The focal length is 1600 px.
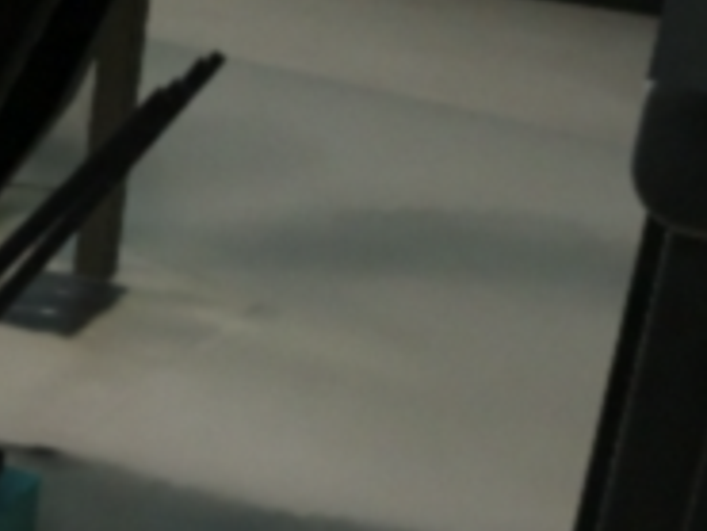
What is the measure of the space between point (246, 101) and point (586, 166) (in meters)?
0.490

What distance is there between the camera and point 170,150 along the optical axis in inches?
76.90

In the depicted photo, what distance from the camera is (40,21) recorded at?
28.03 inches

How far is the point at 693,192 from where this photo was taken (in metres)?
0.453

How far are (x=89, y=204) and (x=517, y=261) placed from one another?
982mm

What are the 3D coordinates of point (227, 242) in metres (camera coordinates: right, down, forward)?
(-0.130, -0.024, 1.652)

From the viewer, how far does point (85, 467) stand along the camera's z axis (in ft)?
3.687

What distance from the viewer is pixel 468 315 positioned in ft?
5.125

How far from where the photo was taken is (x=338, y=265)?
1.641 meters

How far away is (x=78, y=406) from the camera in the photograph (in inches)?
47.91

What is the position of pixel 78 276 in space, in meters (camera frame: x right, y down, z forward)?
(-0.253, 0.011, 1.482)

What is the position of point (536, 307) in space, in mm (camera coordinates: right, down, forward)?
(186, 43, 1619)

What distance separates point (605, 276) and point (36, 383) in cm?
73.8

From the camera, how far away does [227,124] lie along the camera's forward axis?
2128mm

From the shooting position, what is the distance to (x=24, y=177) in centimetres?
173.9
